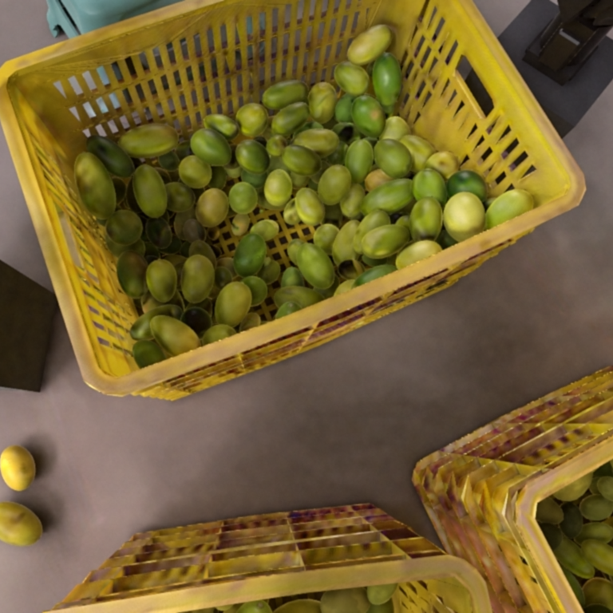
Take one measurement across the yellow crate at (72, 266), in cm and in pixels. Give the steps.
Physical span ≈ 49.1 cm
Opposite edges: (41, 248), (521, 77)
Span in pixels = √((521 - 41)² + (248 - 77)²) = 510 px
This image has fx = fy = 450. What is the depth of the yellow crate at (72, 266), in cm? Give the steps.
Depth = focal length · physical span / span in pixels = 450 · 49.1 / 510 = 43.3 cm
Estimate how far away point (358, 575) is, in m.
0.341
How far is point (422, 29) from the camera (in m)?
0.542
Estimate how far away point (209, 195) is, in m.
0.614
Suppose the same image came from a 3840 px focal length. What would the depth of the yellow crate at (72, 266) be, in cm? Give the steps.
Depth = focal length · physical span / span in pixels = 3840 · 49.1 / 510 = 369.7 cm
